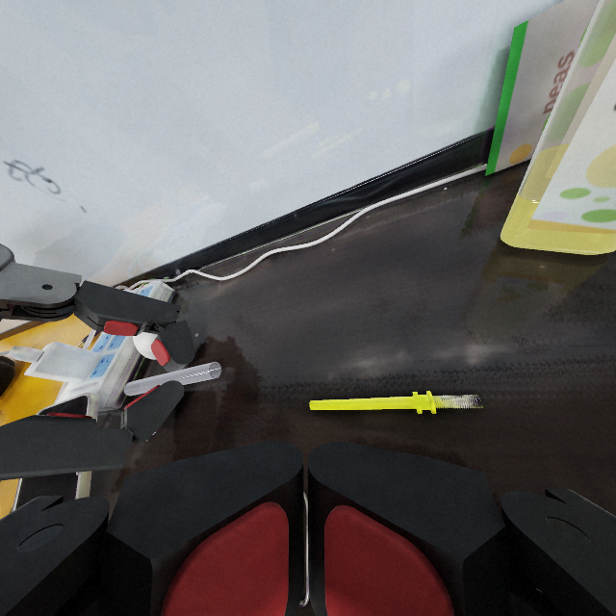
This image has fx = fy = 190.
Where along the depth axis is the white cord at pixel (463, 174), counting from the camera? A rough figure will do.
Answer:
24 cm.
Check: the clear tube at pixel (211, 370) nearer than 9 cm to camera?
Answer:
Nope.
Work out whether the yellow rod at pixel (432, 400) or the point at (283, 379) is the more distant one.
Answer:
The point at (283, 379) is the more distant one.
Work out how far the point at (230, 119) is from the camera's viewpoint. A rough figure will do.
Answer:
Depth: 21 cm.
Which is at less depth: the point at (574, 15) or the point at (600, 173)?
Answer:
The point at (600, 173) is nearer the lens.
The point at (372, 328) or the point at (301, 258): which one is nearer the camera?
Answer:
That would be the point at (372, 328).
